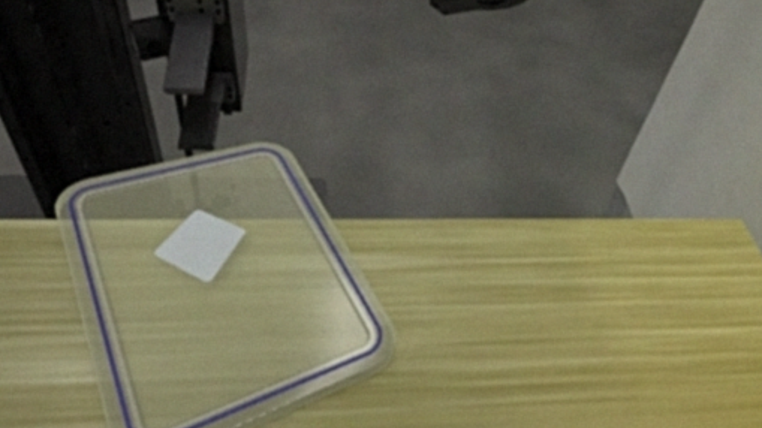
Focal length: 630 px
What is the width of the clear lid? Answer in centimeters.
Around 14.9 cm.
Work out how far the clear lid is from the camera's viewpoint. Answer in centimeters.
Around 37.6 cm.
